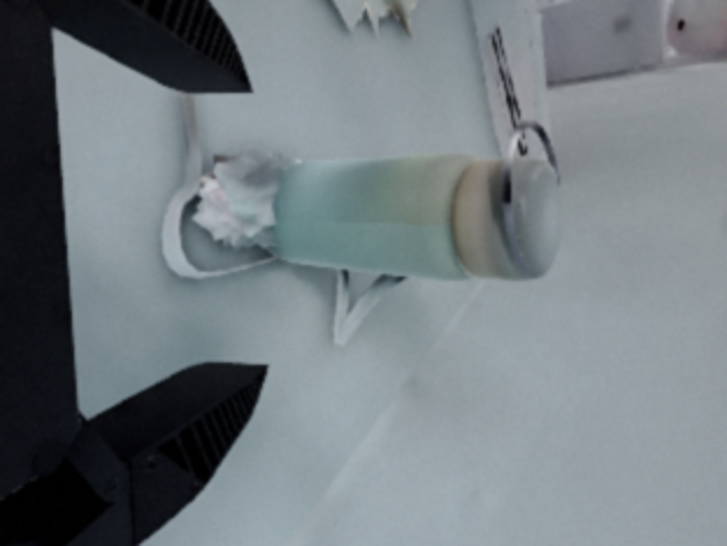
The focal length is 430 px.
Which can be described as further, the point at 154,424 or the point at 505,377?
the point at 505,377

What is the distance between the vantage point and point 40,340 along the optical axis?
7.8 cm

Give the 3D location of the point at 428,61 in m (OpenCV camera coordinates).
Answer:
(0.081, -0.243, 0.497)

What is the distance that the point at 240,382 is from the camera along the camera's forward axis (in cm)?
15.2

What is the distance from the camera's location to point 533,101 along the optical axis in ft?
2.273

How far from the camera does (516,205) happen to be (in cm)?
20.2

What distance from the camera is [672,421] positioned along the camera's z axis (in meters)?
0.343

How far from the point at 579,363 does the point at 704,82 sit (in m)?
1.299

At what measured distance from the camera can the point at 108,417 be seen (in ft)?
0.439

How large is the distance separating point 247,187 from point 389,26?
0.255m

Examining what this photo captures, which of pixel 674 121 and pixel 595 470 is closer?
pixel 595 470

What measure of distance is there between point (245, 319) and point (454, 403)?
0.241 m

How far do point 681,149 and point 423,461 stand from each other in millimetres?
862

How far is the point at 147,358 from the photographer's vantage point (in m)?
0.297

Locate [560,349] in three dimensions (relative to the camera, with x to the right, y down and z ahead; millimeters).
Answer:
(230, 89, 465)

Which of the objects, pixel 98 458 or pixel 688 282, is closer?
pixel 98 458

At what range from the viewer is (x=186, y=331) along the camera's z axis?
314mm

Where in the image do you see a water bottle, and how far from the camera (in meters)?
[312,203], 0.293 meters
